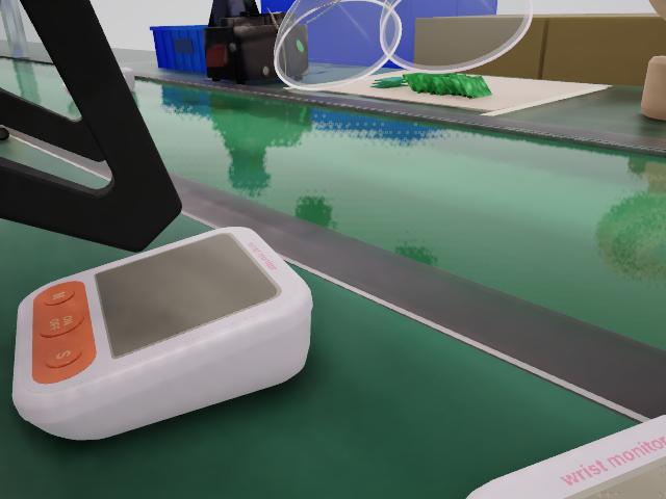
<question>What distance is the point at 509,304 from the camera at? I need it in mm.</question>
<answer>208 mm</answer>
<question>What distance is the point at 628,480 from the camera at? I need it in mm.</question>
<answer>91 mm</answer>
<question>What distance is the point at 611,355 from the camera at? I need it in mm.</question>
<answer>177 mm</answer>
<question>What distance is the point at 273,205 from the camera at? I need it in mm.</question>
<answer>345 mm</answer>
<question>What distance is the point at 637,432 from the camera at? I need it in mm.</question>
<answer>100 mm</answer>
<question>What distance is the point at 149,86 from the camera at? I need it in mm.</question>
<answer>919 mm</answer>
<question>Estimate the camera's range to the point at 195,449. I need it in mm.</question>
<answer>142 mm</answer>
